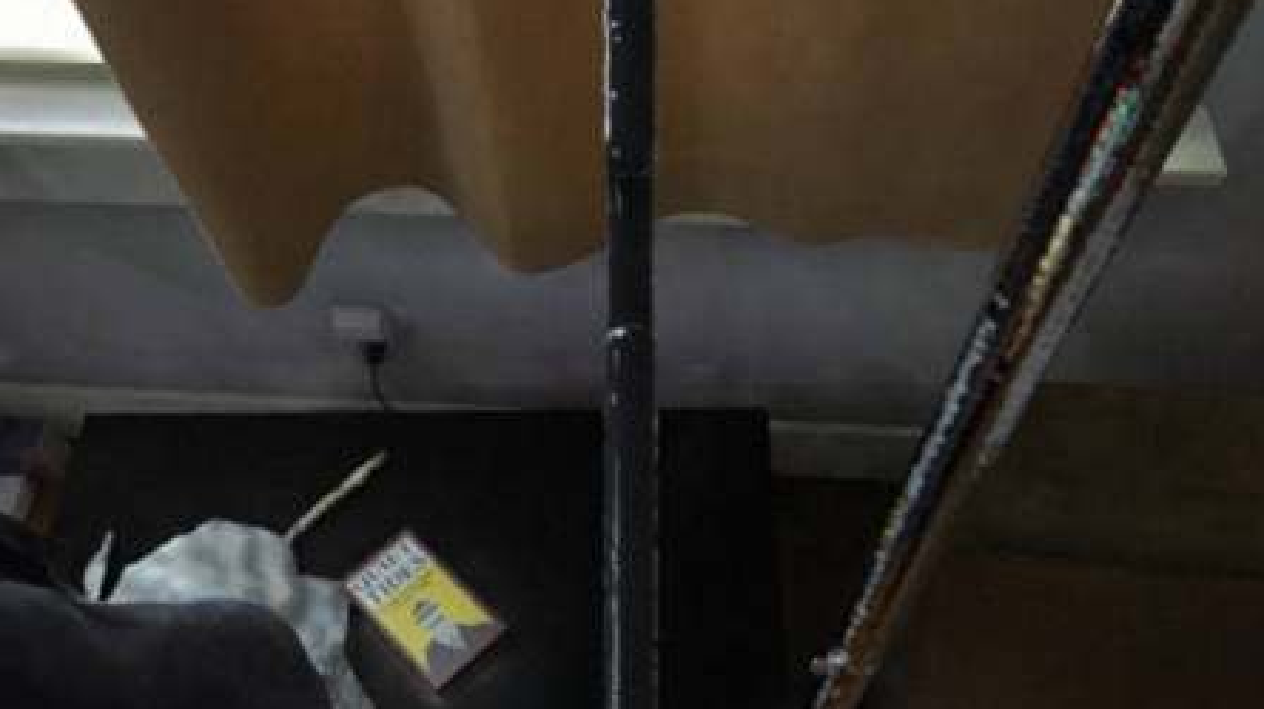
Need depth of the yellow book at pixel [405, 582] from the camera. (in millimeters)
1182 millimeters
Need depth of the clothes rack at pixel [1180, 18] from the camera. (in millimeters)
175 millimeters
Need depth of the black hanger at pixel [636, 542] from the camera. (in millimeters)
131 millimeters
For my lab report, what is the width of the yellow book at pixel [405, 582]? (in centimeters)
10.3 centimeters
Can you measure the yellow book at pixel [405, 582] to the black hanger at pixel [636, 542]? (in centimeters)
108.9 centimeters
